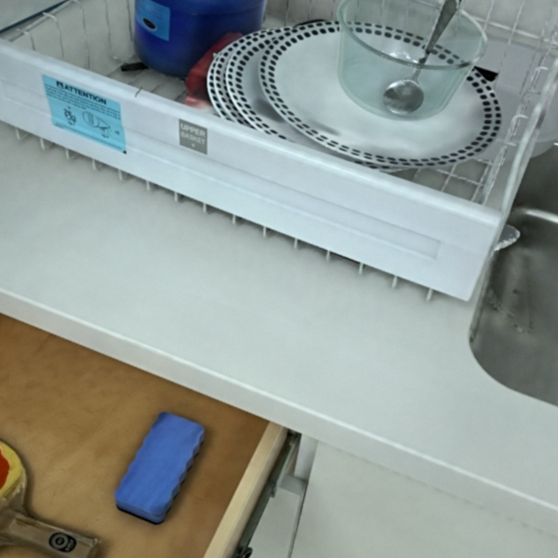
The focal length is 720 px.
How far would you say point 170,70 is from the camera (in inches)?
35.64

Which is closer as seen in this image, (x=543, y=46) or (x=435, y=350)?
(x=435, y=350)

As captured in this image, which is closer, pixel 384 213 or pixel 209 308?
pixel 384 213

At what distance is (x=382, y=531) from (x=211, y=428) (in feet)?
0.678

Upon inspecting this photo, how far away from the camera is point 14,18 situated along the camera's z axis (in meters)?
0.979

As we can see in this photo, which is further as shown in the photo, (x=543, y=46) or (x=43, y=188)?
(x=543, y=46)

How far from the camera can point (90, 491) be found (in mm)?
714

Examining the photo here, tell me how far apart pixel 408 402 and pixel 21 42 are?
71.5cm

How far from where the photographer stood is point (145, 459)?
718mm

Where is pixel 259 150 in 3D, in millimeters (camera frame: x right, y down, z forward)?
(-17, -114, 638)

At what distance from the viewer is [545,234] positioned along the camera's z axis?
3.216 ft

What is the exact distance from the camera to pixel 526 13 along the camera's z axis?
0.933 meters

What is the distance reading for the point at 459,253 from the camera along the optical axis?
2.027 ft

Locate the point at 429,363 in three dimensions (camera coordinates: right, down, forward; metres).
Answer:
(0.134, 0.075, 0.650)

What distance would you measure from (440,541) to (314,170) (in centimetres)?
38.9

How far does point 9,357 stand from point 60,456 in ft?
0.482

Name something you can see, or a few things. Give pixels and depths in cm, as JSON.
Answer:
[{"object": "blue board eraser", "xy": [167, 443], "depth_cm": 73.2}, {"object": "clear bowl", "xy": [380, 55], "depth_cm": 68.4}, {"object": "white wire dish rack", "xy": [170, 129], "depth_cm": 67.1}]

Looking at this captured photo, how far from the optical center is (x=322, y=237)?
2.225 feet
